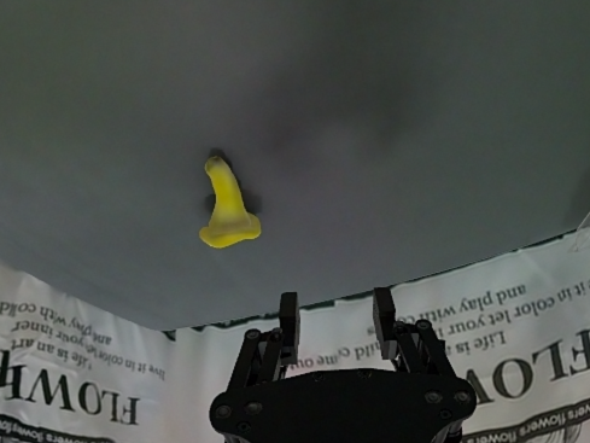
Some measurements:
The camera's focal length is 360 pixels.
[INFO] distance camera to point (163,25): 13 cm
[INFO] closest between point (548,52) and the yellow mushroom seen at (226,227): point (548,52)
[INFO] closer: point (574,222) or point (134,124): point (134,124)
